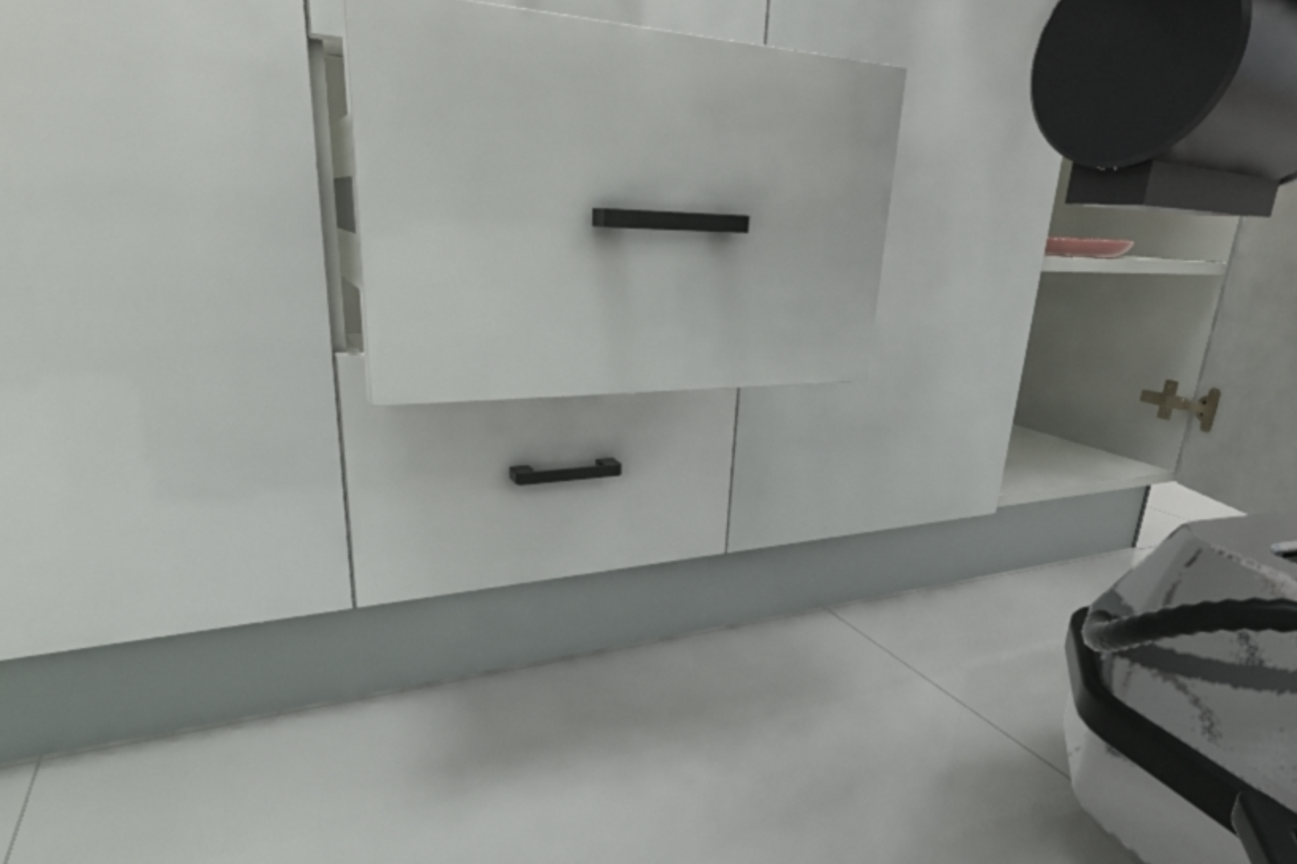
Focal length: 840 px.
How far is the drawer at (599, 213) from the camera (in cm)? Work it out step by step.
Physical size ≈ 22.2 cm
Opposite edges: (576, 395), (624, 24)
Size in pixels = sqrt((624 - 576)^2 + (395 - 24)^2) = 374 px
Depth = focal length * physical size / size in pixels = 840 * 22.2 / 374 = 49.9 cm
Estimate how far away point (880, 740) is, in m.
0.775
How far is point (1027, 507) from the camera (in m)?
1.151
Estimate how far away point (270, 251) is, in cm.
62.1
